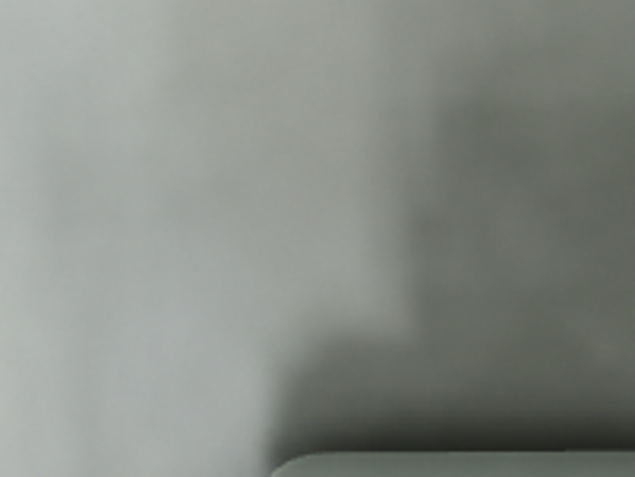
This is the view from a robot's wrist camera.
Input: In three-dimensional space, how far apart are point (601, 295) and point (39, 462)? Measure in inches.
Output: 1.3
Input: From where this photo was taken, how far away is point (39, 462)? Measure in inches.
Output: 3.9
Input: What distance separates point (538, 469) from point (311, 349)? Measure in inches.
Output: 0.5
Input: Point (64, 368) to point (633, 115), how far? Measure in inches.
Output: 1.3
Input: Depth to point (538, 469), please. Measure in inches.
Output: 3.6
